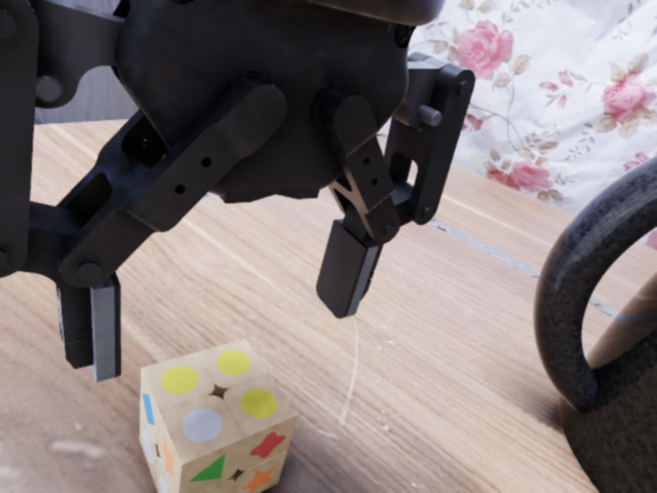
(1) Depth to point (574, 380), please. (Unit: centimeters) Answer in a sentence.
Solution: It's roughly 25.5 cm from the lens.
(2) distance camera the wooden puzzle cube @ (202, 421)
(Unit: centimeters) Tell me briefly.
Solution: Maybe 17.1 cm.
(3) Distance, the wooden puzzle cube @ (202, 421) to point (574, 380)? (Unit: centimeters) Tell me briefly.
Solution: Straight line: 20.9 cm.
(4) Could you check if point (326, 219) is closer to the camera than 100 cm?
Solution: Yes.
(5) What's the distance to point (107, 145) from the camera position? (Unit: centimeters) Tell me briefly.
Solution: 12.2 cm or so.
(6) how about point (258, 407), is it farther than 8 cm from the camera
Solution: Yes.
